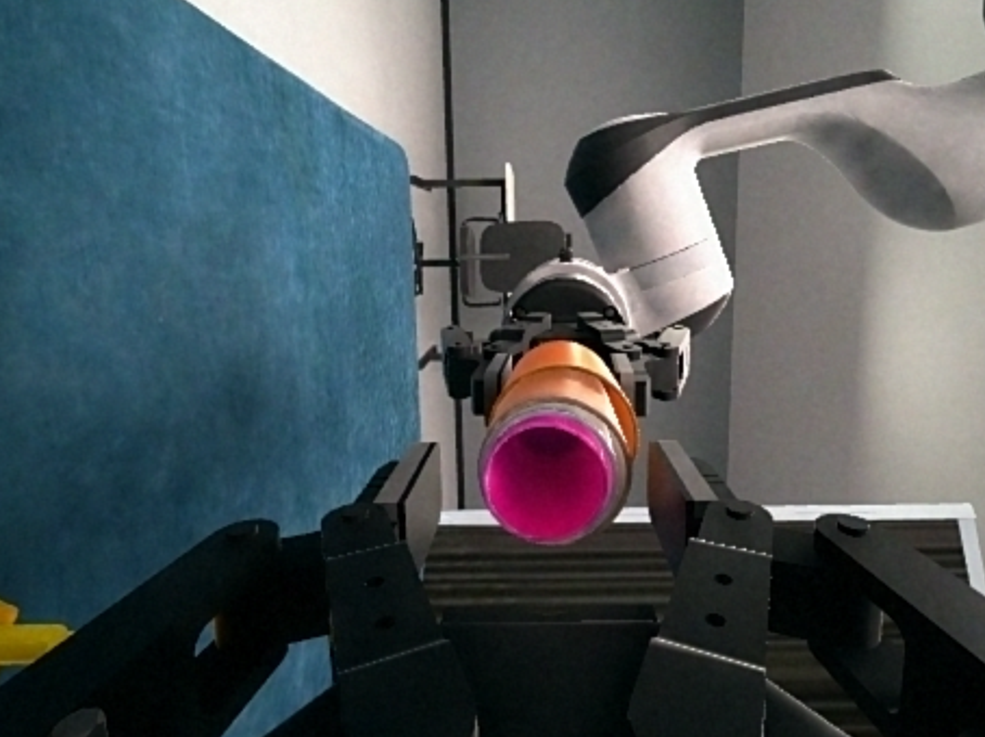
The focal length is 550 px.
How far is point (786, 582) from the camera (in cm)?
9.8
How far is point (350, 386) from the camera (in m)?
0.594
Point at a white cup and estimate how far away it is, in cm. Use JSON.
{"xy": [560, 410], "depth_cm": 13.9}
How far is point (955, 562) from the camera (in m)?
1.020
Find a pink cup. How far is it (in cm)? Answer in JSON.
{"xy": [541, 469], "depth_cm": 17.8}
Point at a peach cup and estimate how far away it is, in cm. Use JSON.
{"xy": [560, 380], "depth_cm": 15.9}
